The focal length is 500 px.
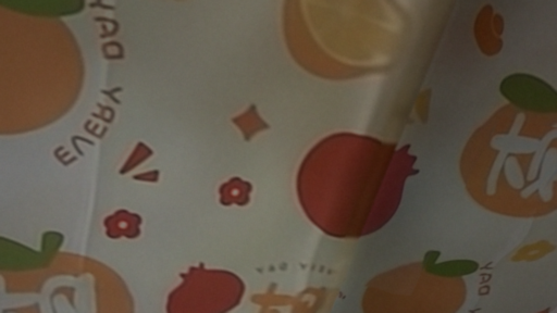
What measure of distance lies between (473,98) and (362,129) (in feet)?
0.318

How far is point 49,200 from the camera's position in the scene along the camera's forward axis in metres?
0.380

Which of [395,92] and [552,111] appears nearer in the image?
[395,92]

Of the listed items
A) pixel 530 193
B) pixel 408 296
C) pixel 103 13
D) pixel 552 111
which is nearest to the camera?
pixel 103 13

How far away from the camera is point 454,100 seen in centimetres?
41.0

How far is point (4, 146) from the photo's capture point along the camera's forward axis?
13.94 inches

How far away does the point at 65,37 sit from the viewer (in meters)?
0.336

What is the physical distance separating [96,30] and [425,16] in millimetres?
233

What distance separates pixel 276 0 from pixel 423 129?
165mm

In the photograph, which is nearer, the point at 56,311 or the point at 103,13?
the point at 103,13

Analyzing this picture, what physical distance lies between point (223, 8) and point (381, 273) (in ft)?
0.992

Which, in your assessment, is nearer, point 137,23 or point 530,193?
point 137,23

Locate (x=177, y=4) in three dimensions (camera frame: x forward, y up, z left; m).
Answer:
(0.342, 0.104, 0.069)

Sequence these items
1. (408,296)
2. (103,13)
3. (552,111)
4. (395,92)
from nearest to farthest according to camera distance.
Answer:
1. (103,13)
2. (395,92)
3. (552,111)
4. (408,296)

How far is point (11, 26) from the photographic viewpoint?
327 mm

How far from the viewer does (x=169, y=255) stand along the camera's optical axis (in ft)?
1.397

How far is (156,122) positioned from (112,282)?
5.88 inches

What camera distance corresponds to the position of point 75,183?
38.0cm

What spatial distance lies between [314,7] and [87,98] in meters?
0.175

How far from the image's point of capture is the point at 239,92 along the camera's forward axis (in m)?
0.380

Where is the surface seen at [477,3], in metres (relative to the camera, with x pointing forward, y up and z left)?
(0.369, 0.113, -0.147)

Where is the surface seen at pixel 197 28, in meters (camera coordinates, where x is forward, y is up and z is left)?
(0.351, 0.090, 0.057)

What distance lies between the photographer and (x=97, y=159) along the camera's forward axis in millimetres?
377
